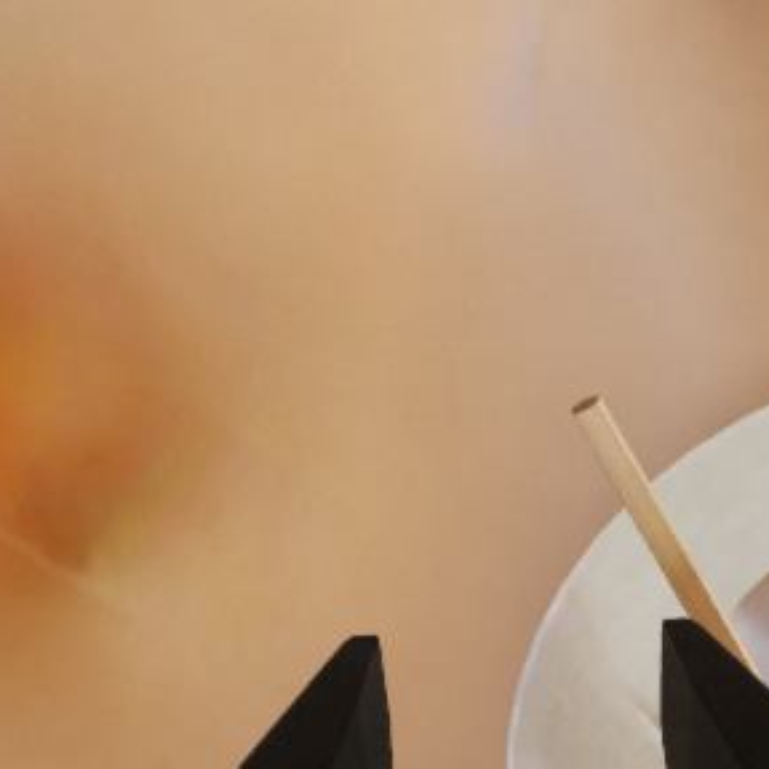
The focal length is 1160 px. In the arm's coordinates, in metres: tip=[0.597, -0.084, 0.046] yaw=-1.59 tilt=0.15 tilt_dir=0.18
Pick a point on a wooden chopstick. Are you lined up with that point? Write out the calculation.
Wooden chopstick: pixel (687, 586)
Where the gripper would land: (517, 318)
Error right in the image ~ 0.021 m
Error up in the image ~ -0.011 m
Image right, in the arm's axes = (cos(yaw), sin(yaw)) = (cos(-1.59), sin(-1.59)) = (-0.019, -1.000)
Image up, in the arm's axes = (-sin(yaw), cos(yaw)) = (1.000, -0.019)
Move = error right * image right + error up * image up = 0.021 * (-0.019, -1.000) + (-0.011) * (1.000, -0.019) = (-0.011, -0.021) m
Goal = tip + move = (0.597, -0.084) + (-0.011, -0.021) = (0.586, -0.105) m
Distance to move = sqrt((-0.011)**2 + (-0.021)**2) = 0.024 m
Lined up (within 0.02 m)? 0.024 >= 0.02, so no
